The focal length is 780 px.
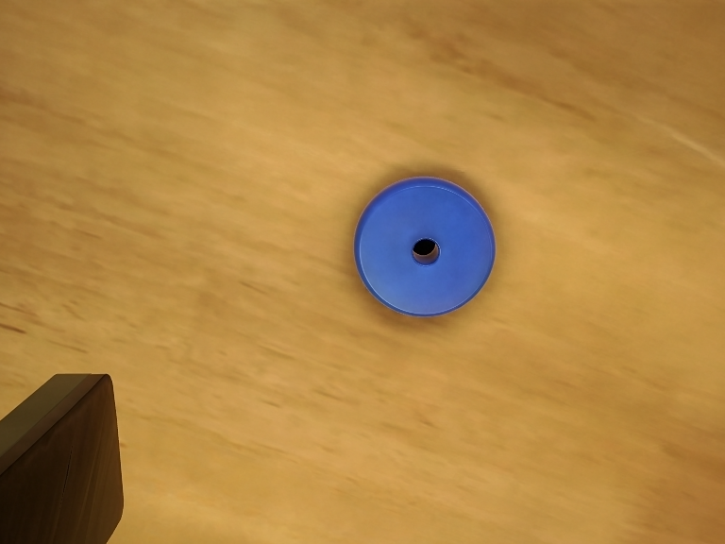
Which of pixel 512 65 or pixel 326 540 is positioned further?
pixel 326 540

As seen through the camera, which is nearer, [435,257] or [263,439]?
[435,257]

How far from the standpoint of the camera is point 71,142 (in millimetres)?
217

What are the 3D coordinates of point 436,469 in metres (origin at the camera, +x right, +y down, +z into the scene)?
(0.023, 0.060, 0.236)

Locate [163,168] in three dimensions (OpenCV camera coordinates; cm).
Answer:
(-5.4, -2.8, 21.8)

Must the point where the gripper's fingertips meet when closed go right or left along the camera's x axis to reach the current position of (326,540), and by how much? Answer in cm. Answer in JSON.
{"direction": "left", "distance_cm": 2.2}

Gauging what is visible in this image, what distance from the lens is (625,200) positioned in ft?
0.699

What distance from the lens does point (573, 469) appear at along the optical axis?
0.767ft

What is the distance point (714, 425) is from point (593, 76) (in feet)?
0.359

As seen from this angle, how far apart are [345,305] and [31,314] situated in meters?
0.090

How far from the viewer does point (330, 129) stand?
0.697 feet

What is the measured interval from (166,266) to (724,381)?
0.542ft

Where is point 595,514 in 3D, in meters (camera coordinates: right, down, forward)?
(0.072, 0.075, 0.237)

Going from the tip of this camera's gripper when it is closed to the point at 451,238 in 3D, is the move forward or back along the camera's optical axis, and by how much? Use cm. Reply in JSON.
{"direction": "forward", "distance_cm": 8.8}

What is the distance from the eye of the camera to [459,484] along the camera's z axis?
237 millimetres

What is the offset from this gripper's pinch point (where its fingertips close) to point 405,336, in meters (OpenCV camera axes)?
(0.002, -0.001, 0.107)

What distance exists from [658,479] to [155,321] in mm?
157

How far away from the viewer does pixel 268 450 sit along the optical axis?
0.237 meters

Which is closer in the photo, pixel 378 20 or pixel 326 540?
pixel 378 20

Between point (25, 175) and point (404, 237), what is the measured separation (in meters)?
0.106

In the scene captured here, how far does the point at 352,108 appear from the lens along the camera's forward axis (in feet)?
0.692

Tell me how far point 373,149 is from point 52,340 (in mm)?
109

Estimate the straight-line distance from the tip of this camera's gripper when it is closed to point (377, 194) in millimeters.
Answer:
101

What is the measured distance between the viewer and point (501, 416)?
231 mm

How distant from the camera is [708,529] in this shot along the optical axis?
0.237 m
